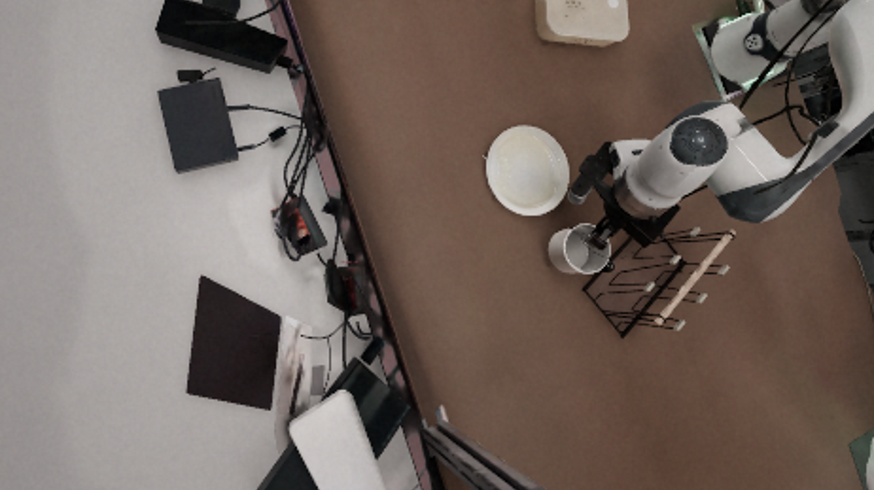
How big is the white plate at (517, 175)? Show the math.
True span: about 18.3 cm
Edges: (527, 126), (527, 215)
Span in pixels = 215 - 126 = 89 px
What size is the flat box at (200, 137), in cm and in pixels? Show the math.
True span: about 15.2 cm
Edges: (188, 83), (208, 168)
Span in pixels = sqrt((208 - 188)^2 + (168 - 83)^2) = 87 px
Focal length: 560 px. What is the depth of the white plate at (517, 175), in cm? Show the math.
Depth = focal length * true span / span in pixels = 560 * 18.3 / 89 = 115.1 cm
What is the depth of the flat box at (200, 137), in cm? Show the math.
Depth = focal length * true span / span in pixels = 560 * 15.2 / 87 = 97.8 cm
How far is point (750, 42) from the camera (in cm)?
123.2
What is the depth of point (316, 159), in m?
1.041
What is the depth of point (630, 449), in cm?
112.9
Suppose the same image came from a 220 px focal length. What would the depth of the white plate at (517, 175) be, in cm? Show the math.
Depth = focal length * true span / span in pixels = 220 * 18.3 / 89 = 45.2 cm
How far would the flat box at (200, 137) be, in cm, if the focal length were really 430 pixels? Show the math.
Depth = focal length * true span / span in pixels = 430 * 15.2 / 87 = 75.1 cm
